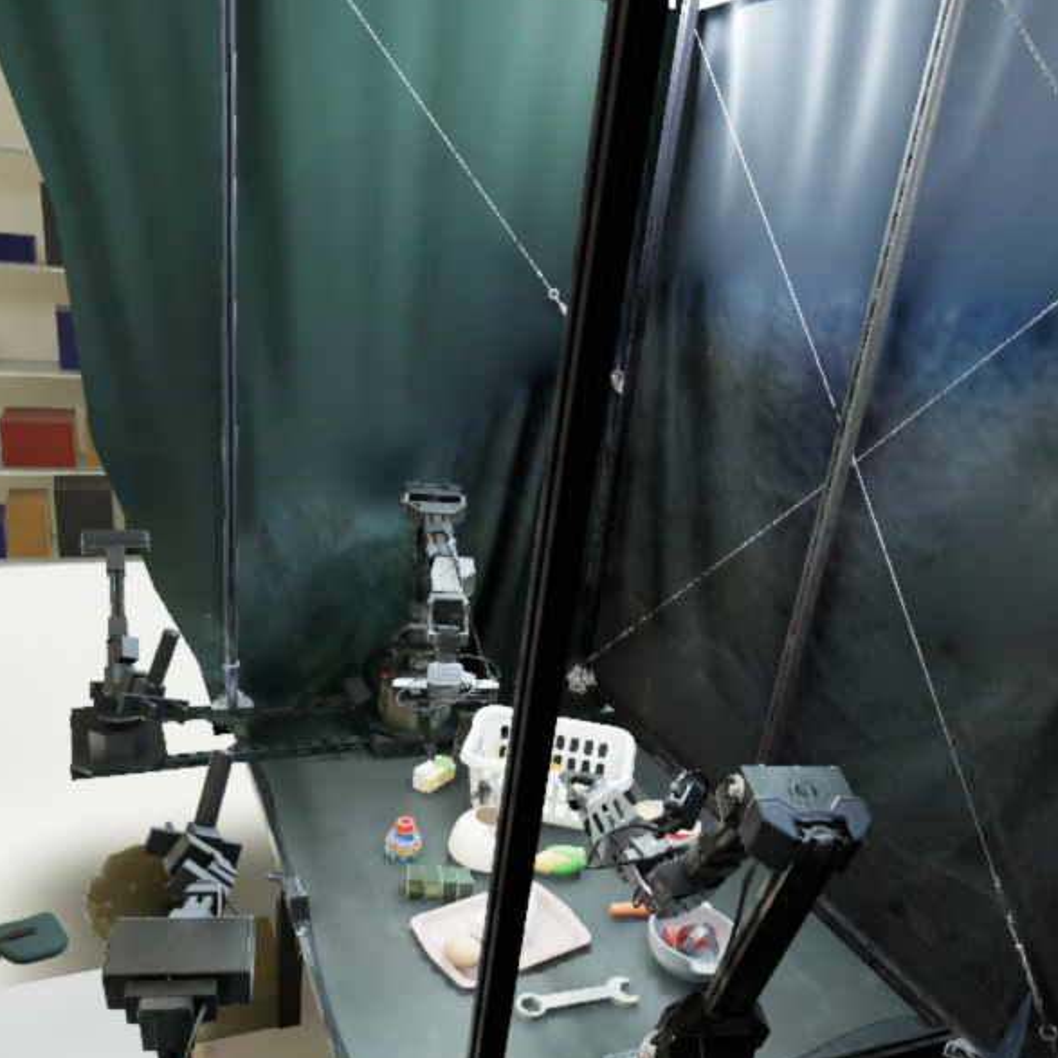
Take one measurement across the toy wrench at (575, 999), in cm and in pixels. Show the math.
Actual span ≈ 14.4 cm
Opposite edges: (515, 1008), (623, 992)
Span in pixels = sqrt((623 - 515)^2 + (1008 - 992)^2) = 109 px
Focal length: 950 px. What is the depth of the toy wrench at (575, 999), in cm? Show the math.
Depth = focal length * actual span / span in pixels = 950 * 14.4 / 109 = 125.5 cm
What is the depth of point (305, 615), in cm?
178.7
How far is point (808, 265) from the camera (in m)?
1.362
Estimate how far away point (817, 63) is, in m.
1.339
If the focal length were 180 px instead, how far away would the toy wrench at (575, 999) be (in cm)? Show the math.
Depth = focal length * actual span / span in pixels = 180 * 14.4 / 109 = 23.8 cm
